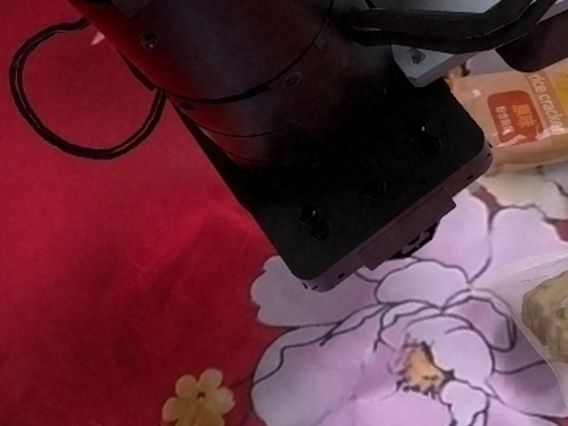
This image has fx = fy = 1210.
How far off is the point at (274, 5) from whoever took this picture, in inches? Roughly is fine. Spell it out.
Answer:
eleven inches
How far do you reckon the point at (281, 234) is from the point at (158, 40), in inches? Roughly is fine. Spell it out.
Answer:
three inches
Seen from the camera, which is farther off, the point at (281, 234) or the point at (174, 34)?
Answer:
the point at (281, 234)
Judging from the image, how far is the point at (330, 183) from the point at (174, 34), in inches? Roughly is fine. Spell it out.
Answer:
three inches
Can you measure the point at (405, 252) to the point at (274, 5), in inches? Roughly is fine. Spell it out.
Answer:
seven inches
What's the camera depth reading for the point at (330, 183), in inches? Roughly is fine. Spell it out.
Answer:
thirteen inches
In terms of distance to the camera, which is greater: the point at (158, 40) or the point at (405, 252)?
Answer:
the point at (405, 252)
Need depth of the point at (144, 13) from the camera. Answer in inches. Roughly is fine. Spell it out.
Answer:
ten inches
